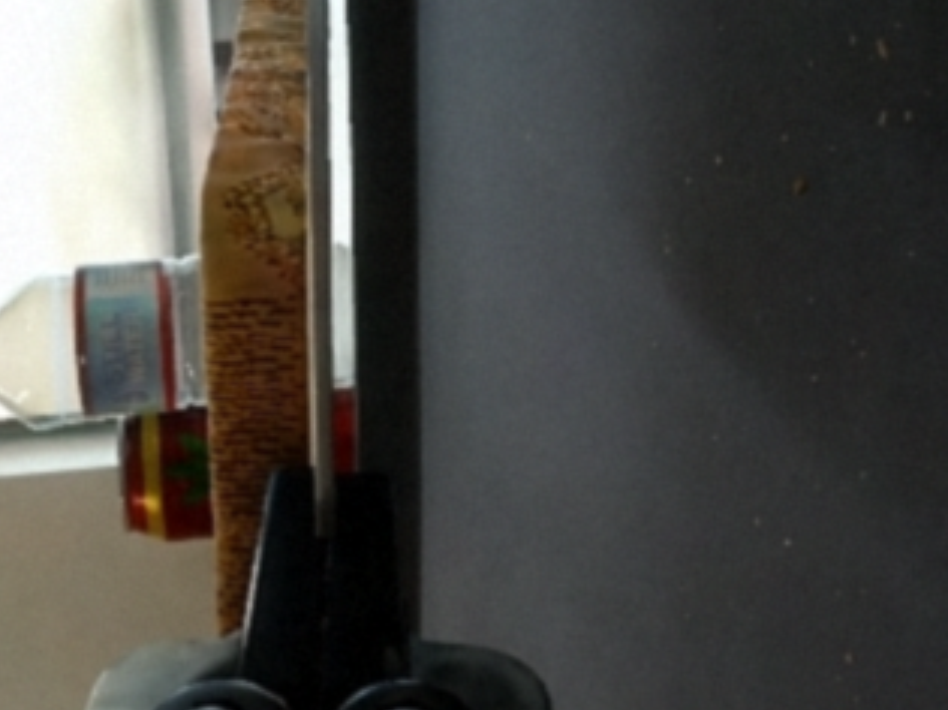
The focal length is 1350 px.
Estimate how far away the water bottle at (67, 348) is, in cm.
54.7
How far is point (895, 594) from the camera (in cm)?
16.3
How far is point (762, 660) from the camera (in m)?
0.20
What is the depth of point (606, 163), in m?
0.27
